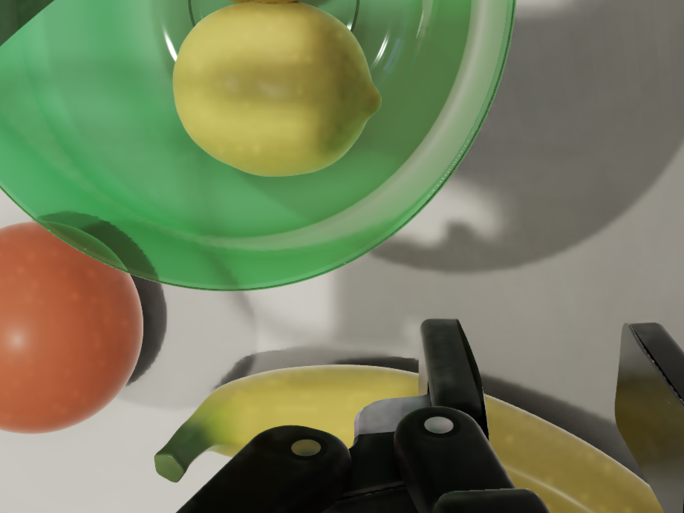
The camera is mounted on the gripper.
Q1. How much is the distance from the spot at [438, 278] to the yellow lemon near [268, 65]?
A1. 10.7 cm

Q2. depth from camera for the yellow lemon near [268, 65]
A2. 24.9 cm

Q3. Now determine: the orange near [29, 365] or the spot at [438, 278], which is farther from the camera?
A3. the spot at [438, 278]

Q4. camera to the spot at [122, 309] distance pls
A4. 29.4 cm

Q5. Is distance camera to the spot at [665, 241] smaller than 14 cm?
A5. no

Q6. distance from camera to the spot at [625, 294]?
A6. 31.0 cm

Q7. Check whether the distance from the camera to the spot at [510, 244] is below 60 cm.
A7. yes

